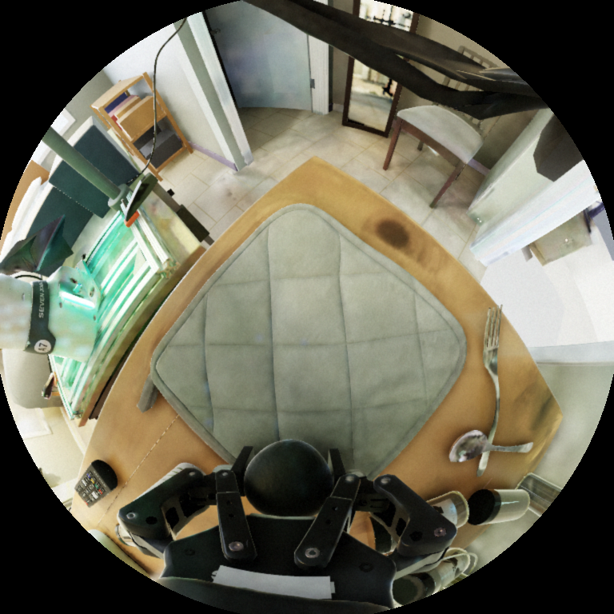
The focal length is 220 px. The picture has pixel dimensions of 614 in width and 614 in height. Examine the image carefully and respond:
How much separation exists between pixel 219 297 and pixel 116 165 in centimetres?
51.9

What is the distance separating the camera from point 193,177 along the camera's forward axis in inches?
50.13

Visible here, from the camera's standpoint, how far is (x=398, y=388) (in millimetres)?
144

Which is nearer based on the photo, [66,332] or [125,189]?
[66,332]

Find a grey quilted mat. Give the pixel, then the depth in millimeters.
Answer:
[247,368], 151 millimeters

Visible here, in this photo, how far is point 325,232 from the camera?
0.166 m

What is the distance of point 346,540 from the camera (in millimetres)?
48

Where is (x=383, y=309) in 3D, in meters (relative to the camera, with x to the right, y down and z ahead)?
(0.057, 0.002, 0.154)

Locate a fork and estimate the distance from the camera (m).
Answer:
(488,364), 0.146 m

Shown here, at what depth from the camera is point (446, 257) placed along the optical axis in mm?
167

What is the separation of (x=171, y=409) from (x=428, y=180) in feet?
5.599

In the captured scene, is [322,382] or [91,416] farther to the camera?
[91,416]

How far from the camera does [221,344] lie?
0.511ft

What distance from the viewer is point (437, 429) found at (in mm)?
143

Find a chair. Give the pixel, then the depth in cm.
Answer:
[445, 134], 67.6 cm

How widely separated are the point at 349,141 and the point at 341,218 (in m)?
1.586

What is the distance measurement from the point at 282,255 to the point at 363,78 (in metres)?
1.707

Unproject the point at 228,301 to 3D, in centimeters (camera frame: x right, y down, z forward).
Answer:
(-6.1, -0.4, 15.9)

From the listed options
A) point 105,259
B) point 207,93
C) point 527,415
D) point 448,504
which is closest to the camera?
point 448,504

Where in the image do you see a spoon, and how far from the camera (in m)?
(465,446), 0.135 m

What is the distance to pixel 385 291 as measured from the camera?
0.513 feet
